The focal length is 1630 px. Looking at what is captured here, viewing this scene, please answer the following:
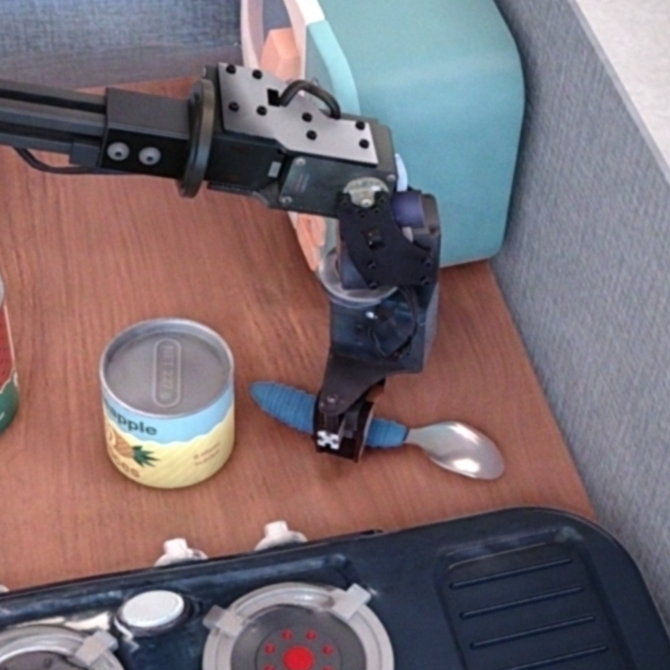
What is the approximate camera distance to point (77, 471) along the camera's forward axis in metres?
0.82

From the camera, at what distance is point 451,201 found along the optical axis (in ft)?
2.84

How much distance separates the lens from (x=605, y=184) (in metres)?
0.76

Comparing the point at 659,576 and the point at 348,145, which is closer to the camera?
the point at 348,145

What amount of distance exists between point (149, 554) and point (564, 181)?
0.904ft

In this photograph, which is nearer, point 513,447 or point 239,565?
point 239,565

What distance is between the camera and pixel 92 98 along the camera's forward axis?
0.68 metres

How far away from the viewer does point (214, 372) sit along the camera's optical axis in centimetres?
80.6

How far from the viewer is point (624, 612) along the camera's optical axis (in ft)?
2.38

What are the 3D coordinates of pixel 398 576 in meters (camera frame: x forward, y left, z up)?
(0.733, -0.029, -0.109)

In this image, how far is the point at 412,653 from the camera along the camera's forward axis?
2.315 feet

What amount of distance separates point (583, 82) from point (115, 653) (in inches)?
13.37

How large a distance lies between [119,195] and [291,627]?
346 mm

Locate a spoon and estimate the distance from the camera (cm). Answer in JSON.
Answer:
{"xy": [463, 447], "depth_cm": 82.4}

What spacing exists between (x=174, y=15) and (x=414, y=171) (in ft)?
0.95

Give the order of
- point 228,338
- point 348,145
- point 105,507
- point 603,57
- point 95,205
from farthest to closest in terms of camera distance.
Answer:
1. point 95,205
2. point 228,338
3. point 105,507
4. point 603,57
5. point 348,145

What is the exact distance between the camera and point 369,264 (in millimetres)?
724

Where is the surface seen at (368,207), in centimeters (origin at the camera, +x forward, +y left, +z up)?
(70.1, -1.4, 5.5)
